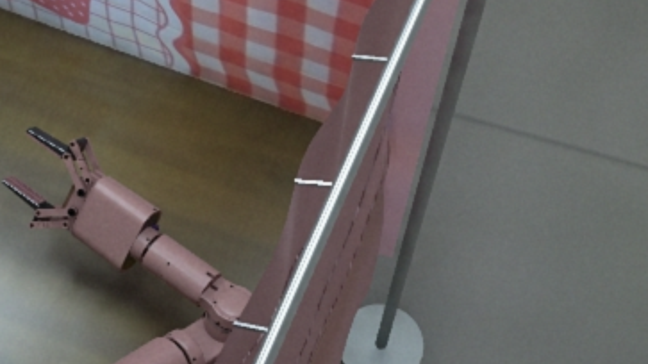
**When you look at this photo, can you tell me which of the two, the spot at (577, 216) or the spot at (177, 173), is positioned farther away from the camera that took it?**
spot at (577, 216)

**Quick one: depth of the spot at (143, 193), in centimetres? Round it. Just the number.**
188

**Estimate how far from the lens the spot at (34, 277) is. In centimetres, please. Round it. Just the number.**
181

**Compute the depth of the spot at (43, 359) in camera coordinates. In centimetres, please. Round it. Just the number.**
176

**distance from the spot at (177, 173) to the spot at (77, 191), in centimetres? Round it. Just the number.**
24

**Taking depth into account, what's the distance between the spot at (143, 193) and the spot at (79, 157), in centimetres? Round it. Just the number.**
22

